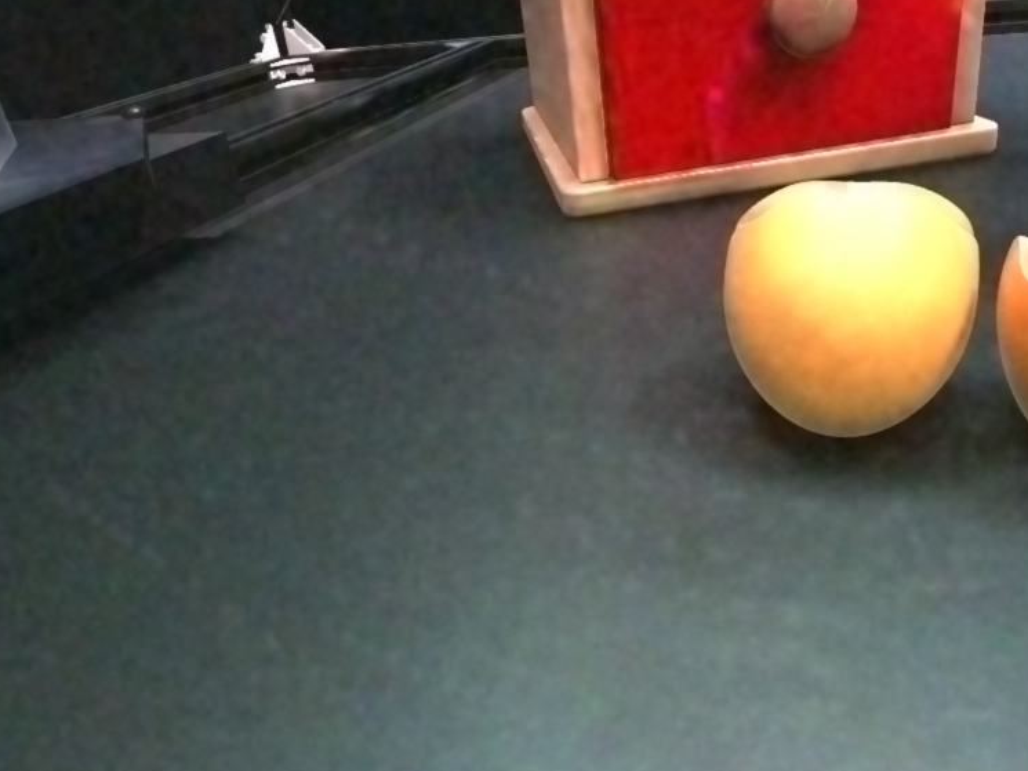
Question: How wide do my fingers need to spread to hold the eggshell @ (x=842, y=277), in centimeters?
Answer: 4

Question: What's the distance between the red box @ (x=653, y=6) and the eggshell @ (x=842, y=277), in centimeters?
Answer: 15

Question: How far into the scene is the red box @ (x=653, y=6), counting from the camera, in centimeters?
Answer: 25

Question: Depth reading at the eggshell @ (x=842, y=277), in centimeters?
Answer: 13

